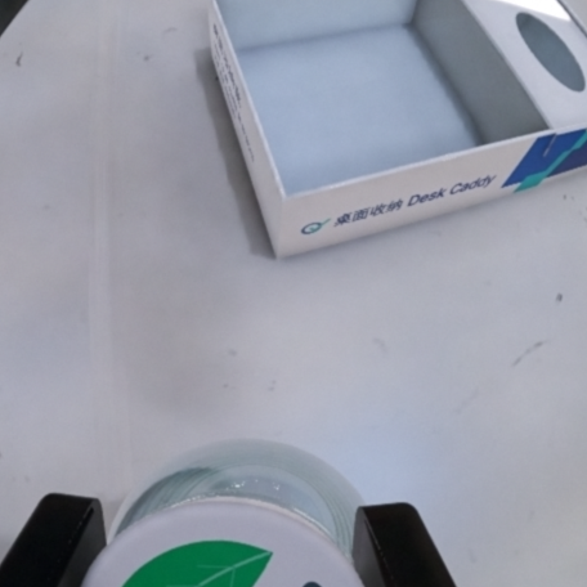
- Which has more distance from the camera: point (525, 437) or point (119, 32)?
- point (119, 32)
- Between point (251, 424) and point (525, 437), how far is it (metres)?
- approximately 0.180 meters
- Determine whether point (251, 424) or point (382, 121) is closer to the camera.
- point (251, 424)
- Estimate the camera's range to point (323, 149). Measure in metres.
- approximately 0.408 meters
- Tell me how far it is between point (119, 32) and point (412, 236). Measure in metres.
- approximately 0.318 meters
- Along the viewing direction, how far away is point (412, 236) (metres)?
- approximately 0.391 meters
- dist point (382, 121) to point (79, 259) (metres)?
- approximately 0.256 meters
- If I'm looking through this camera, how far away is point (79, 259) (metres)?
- approximately 0.368 meters
